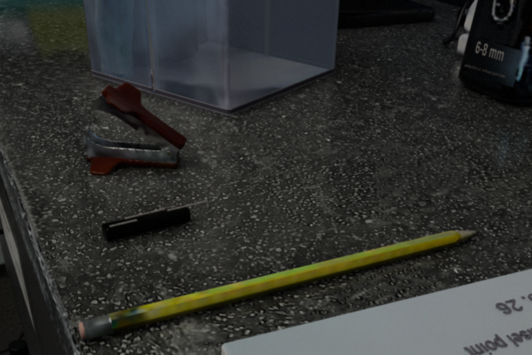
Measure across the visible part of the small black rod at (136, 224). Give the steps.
Physical size ≈ 4.4 cm
Endpoints: (102, 233), (190, 211)
Size in pixels = √((190 - 102)² + (233 - 211)²) = 91 px
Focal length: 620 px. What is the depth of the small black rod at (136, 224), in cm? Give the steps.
Distance from the camera = focal length · physical size / size in pixels = 620 · 4.4 / 91 = 30.0 cm
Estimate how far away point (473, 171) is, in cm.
38.7
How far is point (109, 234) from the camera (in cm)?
29.5
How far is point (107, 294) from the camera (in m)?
0.262
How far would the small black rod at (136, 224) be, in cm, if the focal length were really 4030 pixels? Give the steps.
Distance from the camera = focal length · physical size / size in pixels = 4030 · 4.4 / 91 = 194.9 cm
